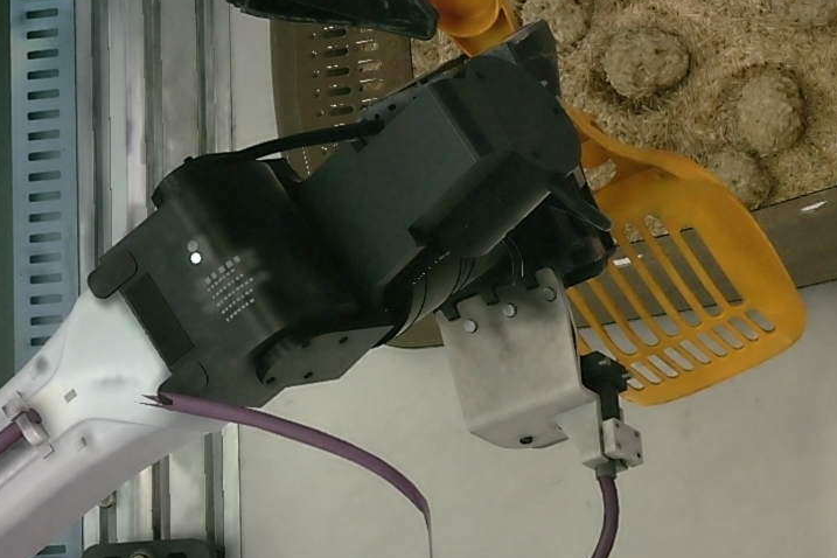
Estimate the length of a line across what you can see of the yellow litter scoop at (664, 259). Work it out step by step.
Real size ≈ 13.5 cm
Edges: (590, 114), (726, 379)
Size in pixels = sqrt((726 - 590)^2 + (379 - 114)^2) = 298 px
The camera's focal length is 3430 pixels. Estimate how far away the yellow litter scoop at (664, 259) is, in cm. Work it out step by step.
Distance = focal length * real size / size in pixels = 3430 * 13.5 / 298 = 155.4 cm
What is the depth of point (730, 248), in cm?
148.8
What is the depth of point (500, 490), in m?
1.741
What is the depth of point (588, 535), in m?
1.726
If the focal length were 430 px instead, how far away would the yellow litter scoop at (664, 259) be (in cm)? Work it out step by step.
Distance = focal length * real size / size in pixels = 430 * 13.5 / 298 = 19.5 cm
